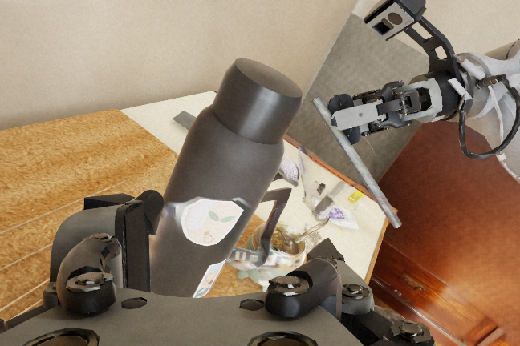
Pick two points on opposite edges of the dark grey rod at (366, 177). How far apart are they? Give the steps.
True size ≈ 17.6 cm
Endpoints: (315, 98), (398, 227)
Size in the image = sqrt((398 - 315)^2 + (227 - 98)^2) = 153 px
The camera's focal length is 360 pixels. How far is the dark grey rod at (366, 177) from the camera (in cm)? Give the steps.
Depth = focal length * true size / size in the image = 360 * 17.6 / 153 = 41.4 cm
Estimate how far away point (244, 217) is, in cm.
36.2
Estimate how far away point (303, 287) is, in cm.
7.6
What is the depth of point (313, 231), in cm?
50.9
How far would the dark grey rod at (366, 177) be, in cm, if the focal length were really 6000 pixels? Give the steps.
Depth = focal length * true size / size in the image = 6000 * 17.6 / 153 = 690.2 cm
